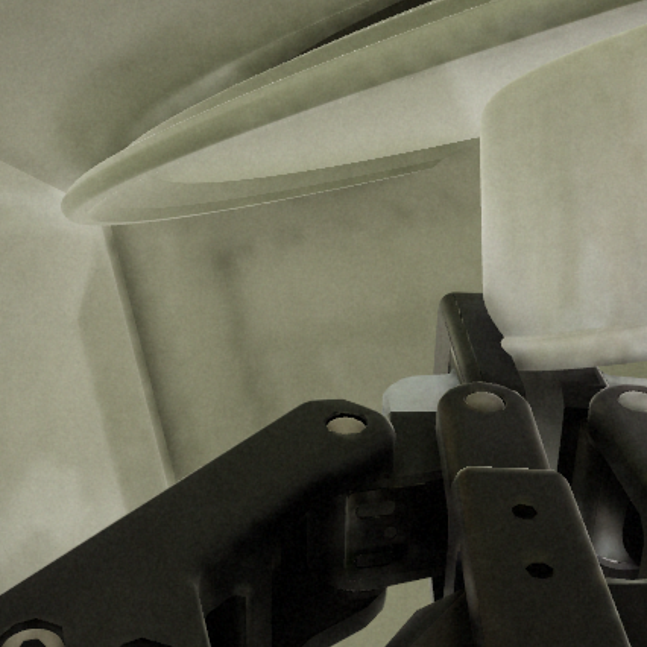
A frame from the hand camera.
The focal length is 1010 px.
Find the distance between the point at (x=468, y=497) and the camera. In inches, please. roughly 4.0 inches
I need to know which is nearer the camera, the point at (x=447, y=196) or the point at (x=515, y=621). the point at (x=515, y=621)
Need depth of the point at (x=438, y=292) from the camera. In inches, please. roughly 15.0 inches
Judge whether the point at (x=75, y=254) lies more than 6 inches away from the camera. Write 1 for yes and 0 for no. 1
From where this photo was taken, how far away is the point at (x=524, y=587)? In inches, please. roughly 3.5 inches
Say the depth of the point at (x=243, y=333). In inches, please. roughly 14.7 inches
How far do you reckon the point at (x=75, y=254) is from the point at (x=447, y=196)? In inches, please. roughly 6.5 inches
